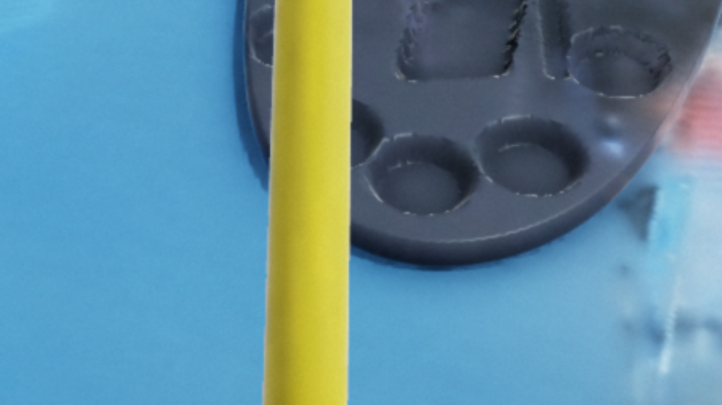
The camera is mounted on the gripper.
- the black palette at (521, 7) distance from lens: 48.9 centimeters
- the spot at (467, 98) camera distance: 45.7 centimeters
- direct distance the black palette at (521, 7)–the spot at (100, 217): 13.9 centimeters
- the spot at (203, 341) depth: 40.7 centimeters
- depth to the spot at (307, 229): 8.8 centimeters
